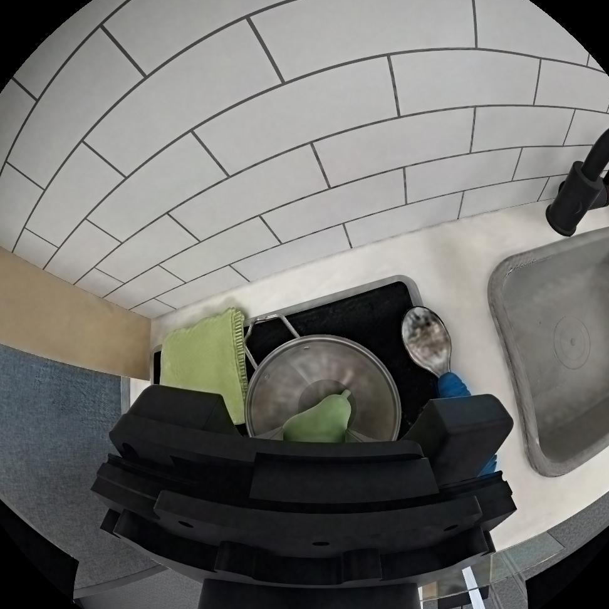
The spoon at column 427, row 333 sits 16 centimetres from the camera.
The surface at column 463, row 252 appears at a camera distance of 18 centimetres.
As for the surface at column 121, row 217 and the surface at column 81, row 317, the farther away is the surface at column 81, row 317.
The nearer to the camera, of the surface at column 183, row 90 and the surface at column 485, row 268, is the surface at column 183, row 90.
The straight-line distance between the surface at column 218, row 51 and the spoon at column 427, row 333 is 19 centimetres.
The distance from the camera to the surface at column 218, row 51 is 6 centimetres.
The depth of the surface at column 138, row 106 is 8 centimetres.
